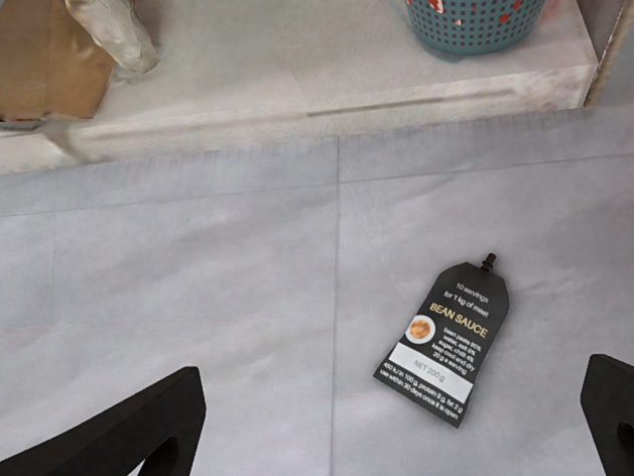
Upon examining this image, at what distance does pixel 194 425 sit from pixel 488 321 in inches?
18.41

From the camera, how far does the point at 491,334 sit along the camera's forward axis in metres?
0.493

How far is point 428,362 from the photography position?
49.2 cm

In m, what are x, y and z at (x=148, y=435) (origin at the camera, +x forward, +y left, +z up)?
(0.081, 0.029, -0.035)

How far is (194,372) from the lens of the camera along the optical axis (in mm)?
100

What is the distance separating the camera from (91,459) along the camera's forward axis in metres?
0.067

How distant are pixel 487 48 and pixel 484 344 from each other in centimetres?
40.1

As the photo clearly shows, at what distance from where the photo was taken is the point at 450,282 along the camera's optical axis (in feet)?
1.753

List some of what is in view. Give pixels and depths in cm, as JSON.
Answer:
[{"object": "black spouted packet", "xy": [462, 298], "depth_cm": 51.7}]

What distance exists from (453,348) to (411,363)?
0.052m

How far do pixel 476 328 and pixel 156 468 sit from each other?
0.469 metres

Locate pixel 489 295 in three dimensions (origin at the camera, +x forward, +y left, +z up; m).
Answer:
(0.511, -0.215, -0.072)

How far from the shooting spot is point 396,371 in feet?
1.653

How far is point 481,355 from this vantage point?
1.589 ft

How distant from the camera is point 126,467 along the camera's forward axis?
0.246ft
